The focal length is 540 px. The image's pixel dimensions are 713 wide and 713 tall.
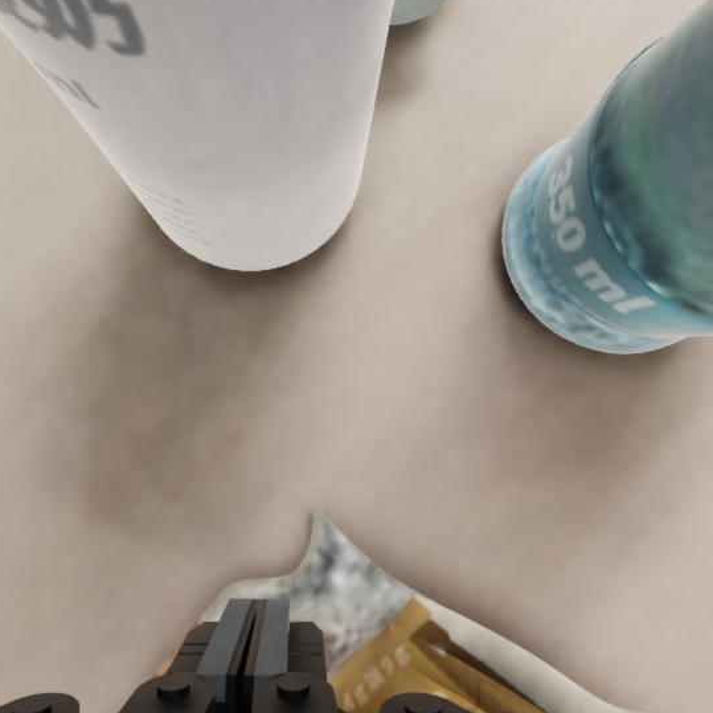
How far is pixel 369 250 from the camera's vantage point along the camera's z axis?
6.73 inches

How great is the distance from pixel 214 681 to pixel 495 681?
0.285 feet

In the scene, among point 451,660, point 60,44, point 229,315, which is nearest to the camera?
point 60,44

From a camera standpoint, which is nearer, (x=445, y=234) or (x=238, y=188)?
(x=238, y=188)

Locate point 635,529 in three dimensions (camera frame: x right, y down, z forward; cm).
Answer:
(8.2, 5.1, 17.2)

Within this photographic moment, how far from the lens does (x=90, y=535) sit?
0.158 metres

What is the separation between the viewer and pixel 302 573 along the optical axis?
15.8 centimetres

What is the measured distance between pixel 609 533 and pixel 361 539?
0.074 m

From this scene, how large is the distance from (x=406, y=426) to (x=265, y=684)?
94mm

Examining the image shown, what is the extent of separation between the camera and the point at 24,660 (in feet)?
0.505

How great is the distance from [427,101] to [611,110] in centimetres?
7.7

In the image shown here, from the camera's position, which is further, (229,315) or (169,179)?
(229,315)

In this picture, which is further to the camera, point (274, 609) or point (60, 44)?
point (274, 609)

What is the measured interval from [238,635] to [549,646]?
10.6cm

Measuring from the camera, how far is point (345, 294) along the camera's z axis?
169mm

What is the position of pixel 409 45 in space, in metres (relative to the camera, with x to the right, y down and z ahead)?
(0.017, -0.103, 0.177)

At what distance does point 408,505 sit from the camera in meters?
0.166

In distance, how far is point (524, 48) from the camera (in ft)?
0.591

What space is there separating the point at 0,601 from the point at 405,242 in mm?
162

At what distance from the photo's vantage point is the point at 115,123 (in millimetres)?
77

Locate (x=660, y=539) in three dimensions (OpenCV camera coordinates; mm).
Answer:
(89, 54, 172)

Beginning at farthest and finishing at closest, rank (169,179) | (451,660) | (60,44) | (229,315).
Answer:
(229,315)
(451,660)
(169,179)
(60,44)

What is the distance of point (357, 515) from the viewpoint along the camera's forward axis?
165 mm
